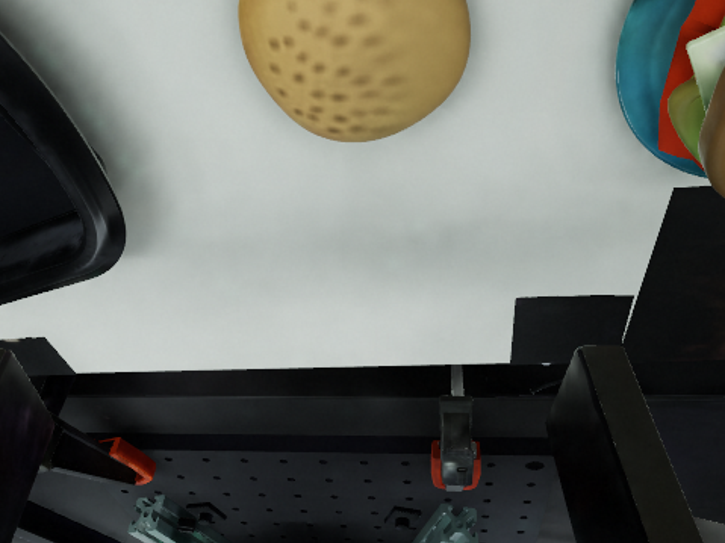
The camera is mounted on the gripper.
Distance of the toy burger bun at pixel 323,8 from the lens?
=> About 0.17 m.
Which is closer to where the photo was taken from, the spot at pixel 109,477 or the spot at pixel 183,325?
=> The spot at pixel 183,325.
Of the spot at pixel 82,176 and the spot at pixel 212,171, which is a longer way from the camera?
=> The spot at pixel 212,171.
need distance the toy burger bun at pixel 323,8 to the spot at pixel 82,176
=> About 0.10 m.
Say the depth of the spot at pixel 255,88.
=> About 0.21 m.
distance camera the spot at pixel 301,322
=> About 0.30 m.
